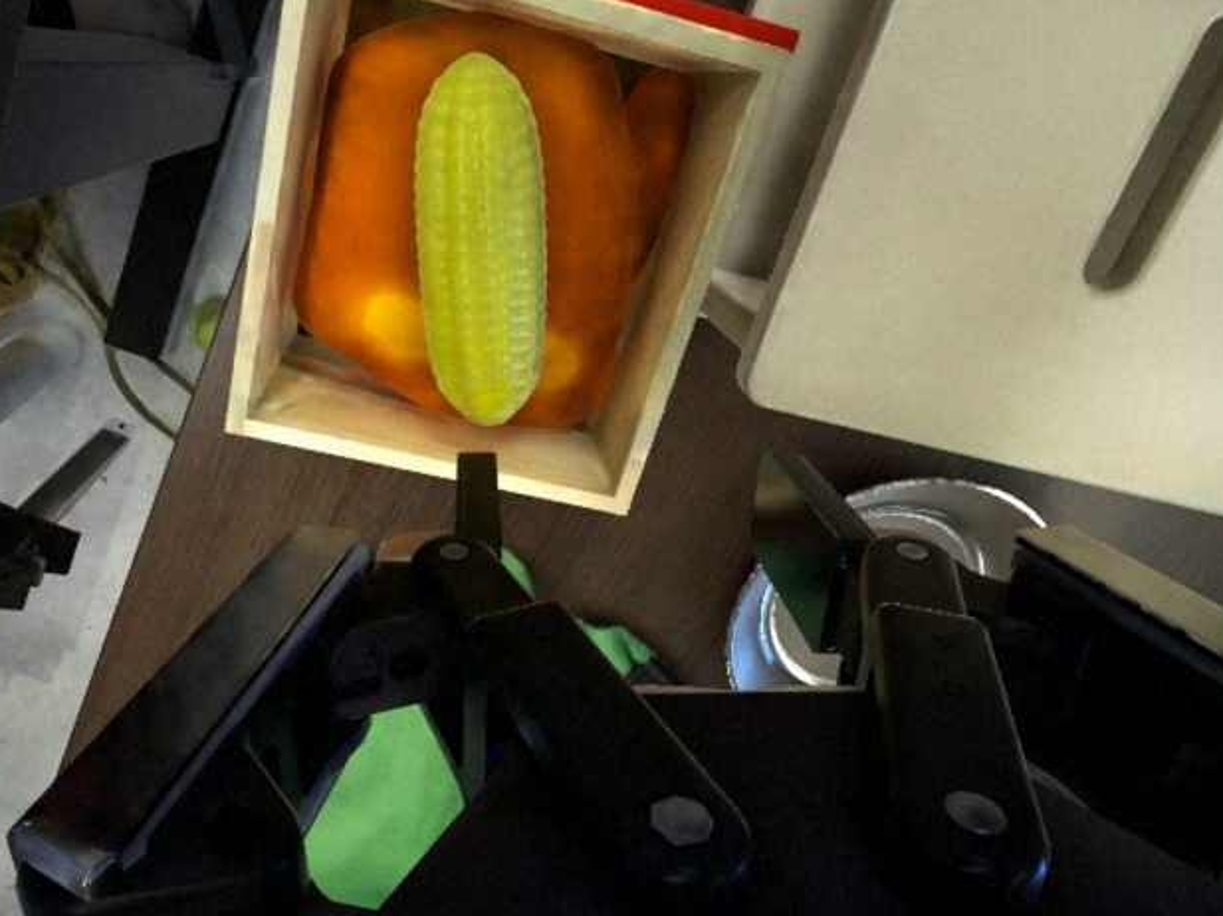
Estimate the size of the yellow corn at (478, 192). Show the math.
True size ≈ 9.2 cm
Opposite edges: (471, 52), (492, 426)
Apparent size = √((492 − 471)² + (426 − 52)²) = 375 px
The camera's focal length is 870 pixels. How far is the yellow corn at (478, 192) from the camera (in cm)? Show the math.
Depth = focal length × true size / apparent size = 870 × 9.2 / 375 = 21.3 cm
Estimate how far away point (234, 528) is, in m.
0.346
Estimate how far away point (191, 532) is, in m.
0.346
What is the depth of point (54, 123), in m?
0.491
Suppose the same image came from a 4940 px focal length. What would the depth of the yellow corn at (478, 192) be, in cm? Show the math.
Depth = focal length × true size / apparent size = 4940 × 9.2 / 375 = 121.2 cm
